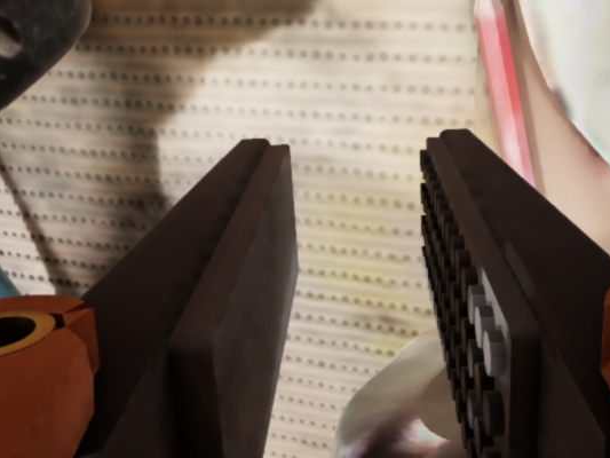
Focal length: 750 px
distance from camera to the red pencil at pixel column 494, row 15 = 189 mm
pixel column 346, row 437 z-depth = 167 mm
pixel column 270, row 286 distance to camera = 81 mm
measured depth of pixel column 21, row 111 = 265 mm
